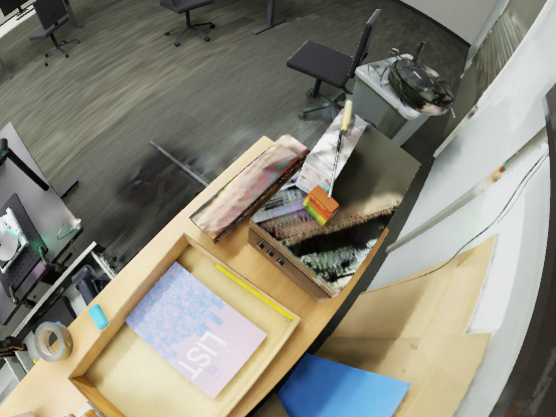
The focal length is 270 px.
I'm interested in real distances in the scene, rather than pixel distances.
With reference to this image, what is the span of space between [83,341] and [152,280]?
28.0 cm

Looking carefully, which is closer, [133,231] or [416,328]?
[416,328]

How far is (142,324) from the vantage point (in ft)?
1.834

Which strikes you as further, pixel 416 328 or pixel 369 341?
pixel 369 341

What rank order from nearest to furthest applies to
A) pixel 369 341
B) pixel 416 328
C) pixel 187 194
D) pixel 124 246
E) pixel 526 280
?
pixel 526 280 < pixel 416 328 < pixel 369 341 < pixel 124 246 < pixel 187 194

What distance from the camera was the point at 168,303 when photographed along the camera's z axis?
0.592m

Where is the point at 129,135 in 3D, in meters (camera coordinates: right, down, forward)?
(-1.223, -0.637, 1.961)

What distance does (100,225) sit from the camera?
160.4 cm

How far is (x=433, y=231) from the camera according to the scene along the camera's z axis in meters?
1.291

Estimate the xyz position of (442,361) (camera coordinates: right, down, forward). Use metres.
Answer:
(0.430, 0.366, 0.516)

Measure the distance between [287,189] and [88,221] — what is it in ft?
5.578

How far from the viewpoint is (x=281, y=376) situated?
1.901 ft

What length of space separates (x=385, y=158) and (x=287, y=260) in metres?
0.385

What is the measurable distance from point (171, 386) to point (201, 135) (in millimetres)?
1861

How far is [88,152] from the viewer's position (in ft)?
6.056

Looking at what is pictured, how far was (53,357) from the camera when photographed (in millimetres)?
447

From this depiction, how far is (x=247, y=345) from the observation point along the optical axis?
58.0 centimetres
